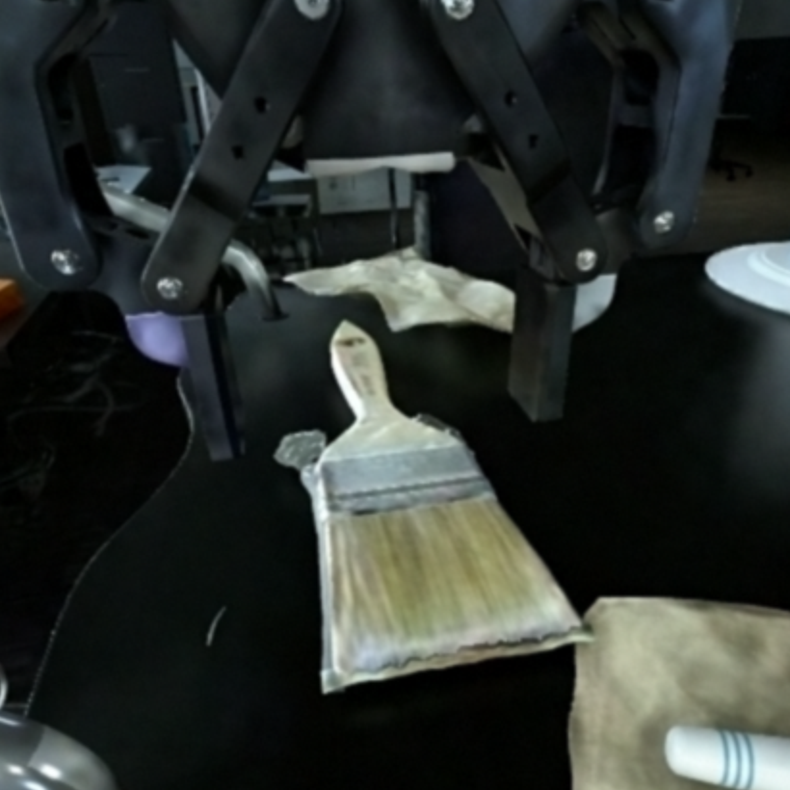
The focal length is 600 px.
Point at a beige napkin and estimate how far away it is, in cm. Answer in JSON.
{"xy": [407, 301], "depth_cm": 30.4}
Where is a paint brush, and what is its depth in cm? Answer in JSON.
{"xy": [411, 480], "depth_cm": 18.2}
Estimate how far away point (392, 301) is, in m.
0.303
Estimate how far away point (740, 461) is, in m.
0.214
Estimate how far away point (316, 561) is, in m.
0.173
